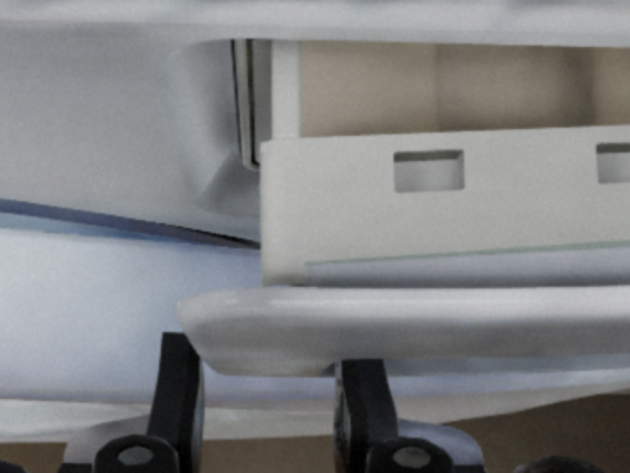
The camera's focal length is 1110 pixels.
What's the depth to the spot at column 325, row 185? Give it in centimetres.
It's 14.5 centimetres away.
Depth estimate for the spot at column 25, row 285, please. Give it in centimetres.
It's roughly 22.5 centimetres from the lens.
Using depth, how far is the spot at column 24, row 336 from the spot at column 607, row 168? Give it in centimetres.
Roughly 12.5 centimetres in a straight line.
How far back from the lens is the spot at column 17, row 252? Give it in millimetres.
Its depth is about 225 millimetres.
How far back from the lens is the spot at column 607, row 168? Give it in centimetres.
Roughly 15.4 centimetres from the viewpoint.
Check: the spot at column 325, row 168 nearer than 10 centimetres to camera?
no
